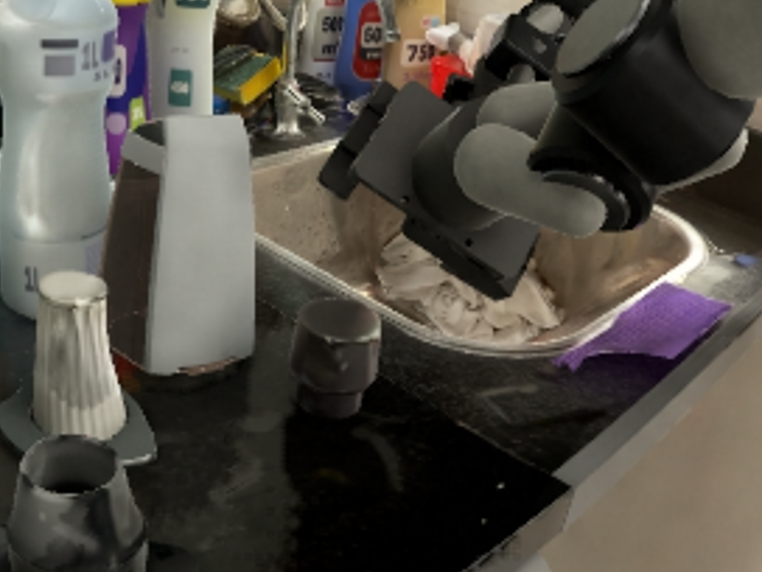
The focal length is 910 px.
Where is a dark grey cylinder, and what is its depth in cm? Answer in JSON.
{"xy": [331, 388], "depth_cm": 54.1}
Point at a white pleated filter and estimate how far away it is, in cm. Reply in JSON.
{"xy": [65, 332], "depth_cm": 47.5}
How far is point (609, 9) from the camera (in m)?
0.326
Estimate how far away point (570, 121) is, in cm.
36.9
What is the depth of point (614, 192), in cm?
35.9
